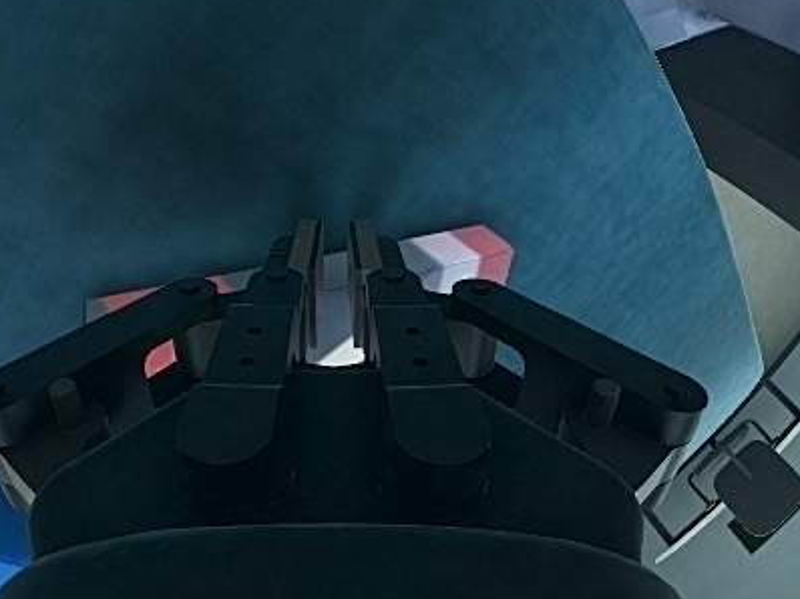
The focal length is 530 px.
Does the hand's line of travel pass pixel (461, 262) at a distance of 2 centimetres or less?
No.
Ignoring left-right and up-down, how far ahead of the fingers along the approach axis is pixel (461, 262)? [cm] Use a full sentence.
The remaining forward travel before the fingers are even with pixel (461, 262) is 2.1 centimetres.
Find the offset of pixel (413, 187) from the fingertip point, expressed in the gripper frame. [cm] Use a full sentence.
To bring the fingertips to pixel (413, 187), the gripper must move 2.6 centimetres right, 1.3 centimetres up and 2.9 centimetres forward.
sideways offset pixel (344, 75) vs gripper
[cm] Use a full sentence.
The side offset from the fingertips to pixel (344, 75) works out to 0.3 centimetres right.
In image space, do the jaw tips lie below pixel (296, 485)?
No.
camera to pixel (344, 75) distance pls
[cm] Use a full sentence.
Pixel (344, 75) has a depth from the camera of 14.6 centimetres.
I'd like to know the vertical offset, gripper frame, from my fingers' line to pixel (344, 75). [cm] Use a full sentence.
The end-effector-frame vertical offset from the gripper line to pixel (344, 75) comes out to 5.2 centimetres up.
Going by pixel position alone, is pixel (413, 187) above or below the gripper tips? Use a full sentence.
Pixel (413, 187) appears above the gripper tips in the picture.
